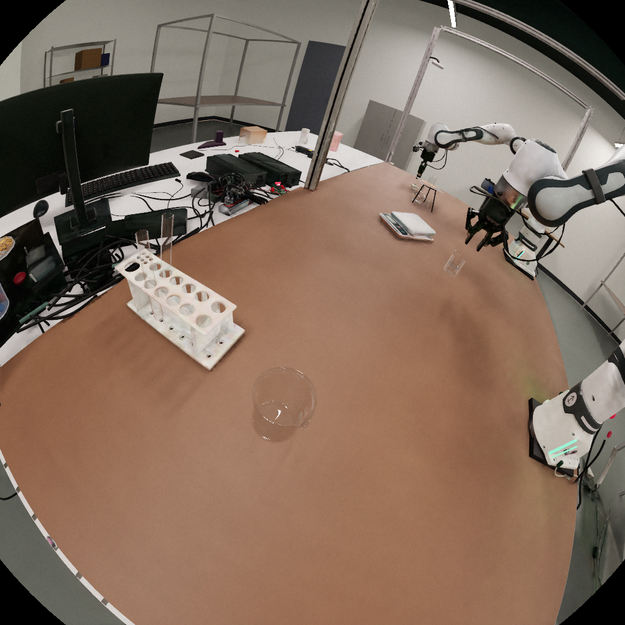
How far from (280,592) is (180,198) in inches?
37.32

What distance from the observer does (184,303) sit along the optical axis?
1.166 feet

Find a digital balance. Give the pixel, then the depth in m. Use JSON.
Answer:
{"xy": [400, 223], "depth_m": 0.916}

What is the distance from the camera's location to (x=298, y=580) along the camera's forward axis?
224mm

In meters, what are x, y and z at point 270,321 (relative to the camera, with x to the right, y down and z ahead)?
(-0.077, 0.016, 0.500)

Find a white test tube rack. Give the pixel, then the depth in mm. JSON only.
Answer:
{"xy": [179, 315], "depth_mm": 340}

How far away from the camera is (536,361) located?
64.3 centimetres

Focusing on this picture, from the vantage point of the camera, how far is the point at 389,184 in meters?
1.357

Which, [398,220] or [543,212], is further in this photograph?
[398,220]

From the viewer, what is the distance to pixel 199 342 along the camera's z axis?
38.9cm

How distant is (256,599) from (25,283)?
659mm

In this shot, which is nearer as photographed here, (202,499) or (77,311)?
(202,499)

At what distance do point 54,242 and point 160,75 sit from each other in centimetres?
53.4

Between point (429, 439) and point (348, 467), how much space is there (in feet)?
0.523

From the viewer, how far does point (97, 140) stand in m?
0.463

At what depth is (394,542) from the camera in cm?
27.7

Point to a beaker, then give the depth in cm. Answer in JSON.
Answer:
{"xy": [273, 419], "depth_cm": 37.1}

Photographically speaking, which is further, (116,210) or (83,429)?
(116,210)

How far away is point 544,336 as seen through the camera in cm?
76.0

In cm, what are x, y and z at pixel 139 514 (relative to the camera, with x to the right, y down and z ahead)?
(-21.6, 25.2, 22.8)
